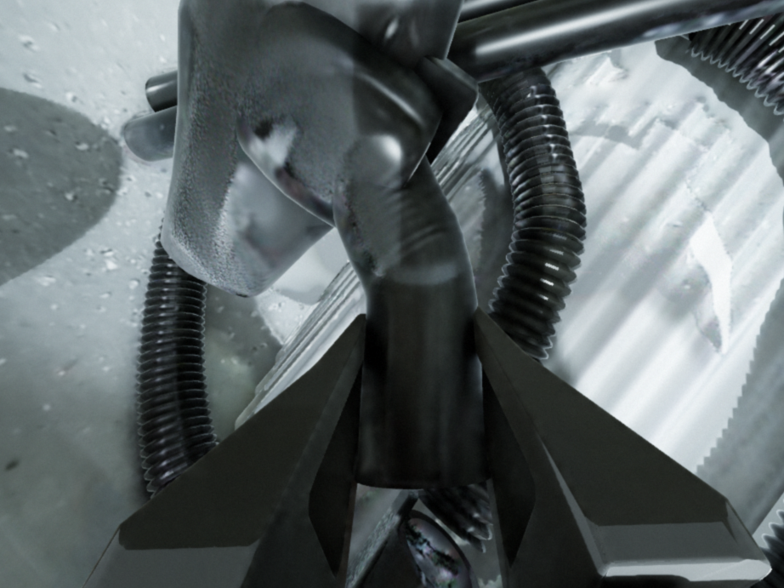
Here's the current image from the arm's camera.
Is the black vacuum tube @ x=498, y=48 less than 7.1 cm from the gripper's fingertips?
No.
